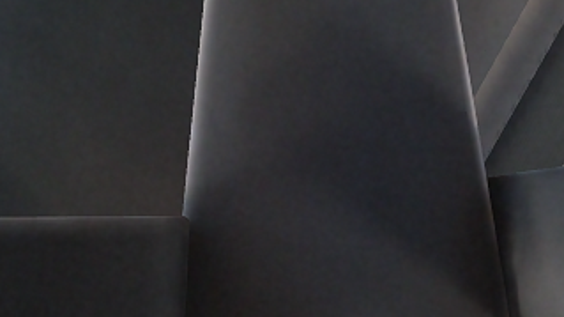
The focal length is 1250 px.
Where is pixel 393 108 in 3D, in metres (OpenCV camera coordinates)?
(0.007, -0.003, 0.081)

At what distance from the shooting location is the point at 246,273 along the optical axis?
0.074m

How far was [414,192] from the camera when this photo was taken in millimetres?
78

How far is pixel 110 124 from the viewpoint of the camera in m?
0.265

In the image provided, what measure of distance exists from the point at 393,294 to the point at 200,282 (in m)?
0.012

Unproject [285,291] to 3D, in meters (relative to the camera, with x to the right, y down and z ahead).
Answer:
(0.000, 0.008, 0.074)

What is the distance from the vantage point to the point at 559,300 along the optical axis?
67mm

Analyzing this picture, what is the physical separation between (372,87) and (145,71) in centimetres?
18.2

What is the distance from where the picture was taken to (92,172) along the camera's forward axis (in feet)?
0.872

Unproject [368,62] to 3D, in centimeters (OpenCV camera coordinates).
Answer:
(0.6, -0.6, 8.3)

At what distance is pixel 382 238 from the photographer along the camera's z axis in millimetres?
76

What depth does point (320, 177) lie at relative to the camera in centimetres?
7.8

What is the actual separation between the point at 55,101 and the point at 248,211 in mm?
205

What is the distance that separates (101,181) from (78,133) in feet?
0.044

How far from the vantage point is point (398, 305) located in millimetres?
73

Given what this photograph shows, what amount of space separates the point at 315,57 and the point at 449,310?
20 mm

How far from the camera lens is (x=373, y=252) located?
75mm
